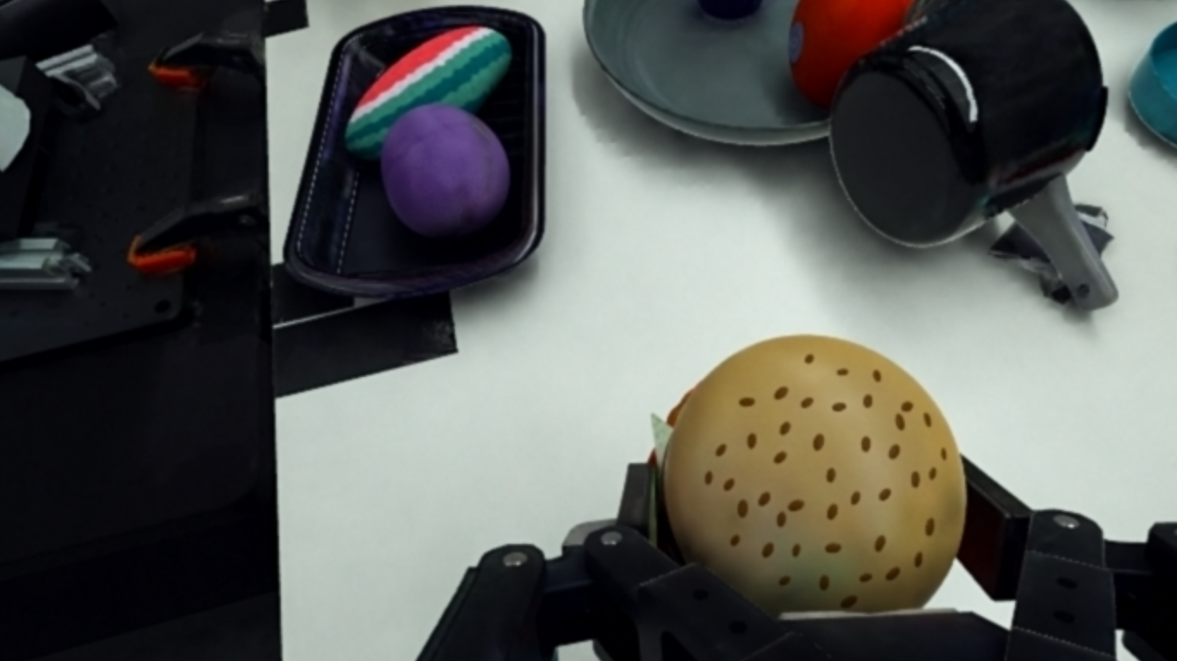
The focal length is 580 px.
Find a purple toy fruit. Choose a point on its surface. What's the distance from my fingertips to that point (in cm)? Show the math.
Where the fingertips would meet: at (785, 478), depth ~ 17.0 cm
Purple toy fruit: at (455, 181), depth ~ 32.4 cm
Forward = object depth - fingertip depth = 32.4 - 17.0 = 15.4 cm
Right of the fingertips ~ -14.9 cm
Down from the fingertips ~ -14.5 cm
Distance = sqrt(forward**2 + right**2 + down**2) = sqrt(15.4**2 + (-14.9)**2 + (-14.5)**2) = 25.9 cm
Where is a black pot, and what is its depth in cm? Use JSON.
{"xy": [962, 145], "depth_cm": 26.9}
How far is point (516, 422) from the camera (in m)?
0.321
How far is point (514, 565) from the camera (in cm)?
10.9
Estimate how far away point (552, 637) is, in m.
0.114
